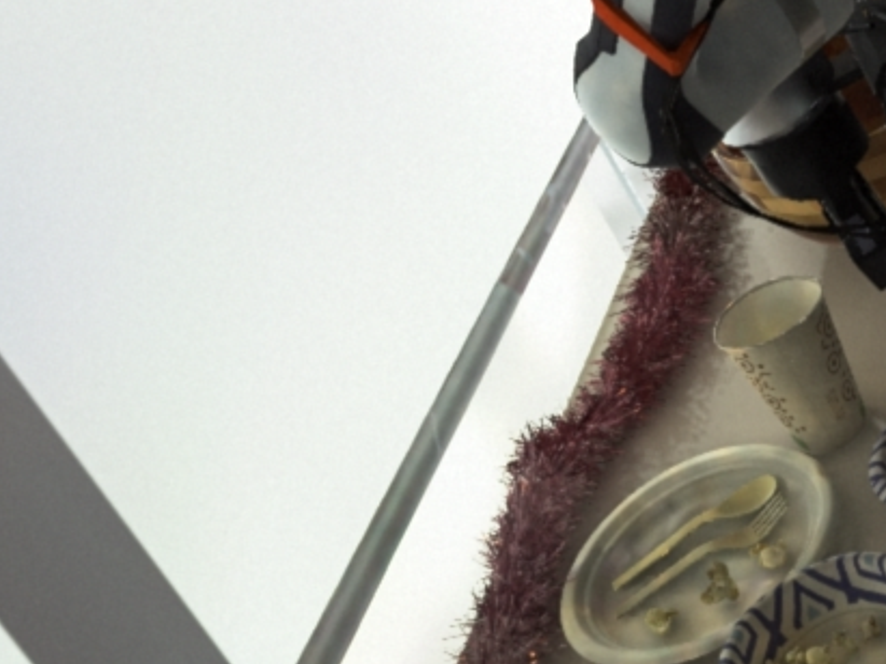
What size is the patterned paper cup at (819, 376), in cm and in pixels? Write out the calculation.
Physical span ≈ 13.5 cm
Edge pixels: (749, 289), (862, 429)
Span in pixels = √((862 - 749)² + (429 - 289)²) = 180 px
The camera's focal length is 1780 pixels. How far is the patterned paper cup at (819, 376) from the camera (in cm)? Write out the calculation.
Distance from the camera = focal length · physical span / span in pixels = 1780 · 13.5 / 180 = 133.5 cm
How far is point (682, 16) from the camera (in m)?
0.90
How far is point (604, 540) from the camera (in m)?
1.36
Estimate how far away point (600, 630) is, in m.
1.27
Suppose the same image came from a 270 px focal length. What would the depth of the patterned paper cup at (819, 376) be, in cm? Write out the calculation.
Distance from the camera = focal length · physical span / span in pixels = 270 · 13.5 / 180 = 20.2 cm
